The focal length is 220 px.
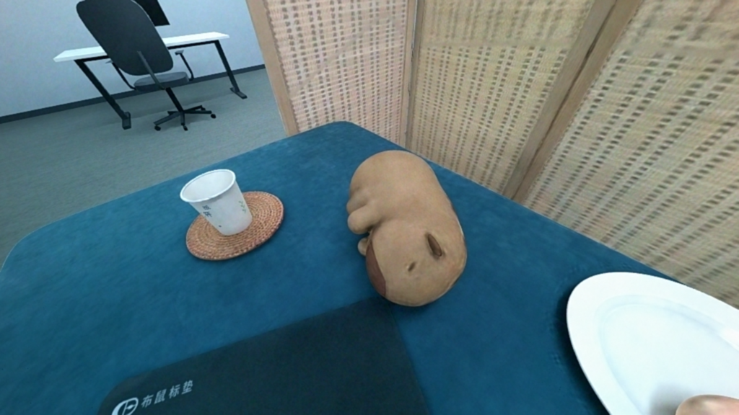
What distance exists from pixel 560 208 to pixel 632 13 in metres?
0.393

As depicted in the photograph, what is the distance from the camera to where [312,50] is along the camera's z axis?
582 millimetres

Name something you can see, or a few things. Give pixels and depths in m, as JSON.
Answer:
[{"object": "brown capybara plush", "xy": [429, 256], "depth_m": 0.215}, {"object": "brown rattan coaster", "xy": [228, 246], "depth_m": 0.345}, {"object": "white paper cup", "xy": [211, 188], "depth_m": 0.359}]

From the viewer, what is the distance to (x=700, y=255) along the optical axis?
1.434ft

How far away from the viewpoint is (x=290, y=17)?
519mm

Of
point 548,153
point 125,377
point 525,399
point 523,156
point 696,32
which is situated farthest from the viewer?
point 523,156

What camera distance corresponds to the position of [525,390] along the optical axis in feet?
0.692

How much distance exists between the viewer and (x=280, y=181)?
47.5 centimetres

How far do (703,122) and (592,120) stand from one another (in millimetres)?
134

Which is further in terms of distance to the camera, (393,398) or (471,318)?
(471,318)

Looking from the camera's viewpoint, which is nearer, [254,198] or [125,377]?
[125,377]

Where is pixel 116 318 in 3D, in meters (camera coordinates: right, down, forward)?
(-0.317, 0.139, 0.282)

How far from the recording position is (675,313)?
0.801ft

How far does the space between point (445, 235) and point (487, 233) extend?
0.160 meters

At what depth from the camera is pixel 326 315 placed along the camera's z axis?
10.52 inches

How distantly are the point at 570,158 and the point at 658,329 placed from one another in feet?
1.328

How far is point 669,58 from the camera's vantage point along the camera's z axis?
1.180ft

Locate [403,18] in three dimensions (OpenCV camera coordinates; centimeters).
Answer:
(10.2, -57.3, 68.1)
